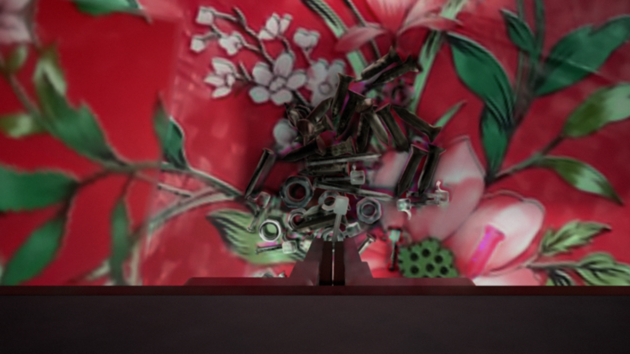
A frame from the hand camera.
the nut near (x=285, y=190) side relative to gripper (left/right) = left
the small metal fastener near (x=260, y=199) lateral position vs fingertips (centimetres; positive means left) = 3.0
wrist image vertical delta from the tool axis to the nut near (x=285, y=190) (centimetres; count down as positive) = -2.0
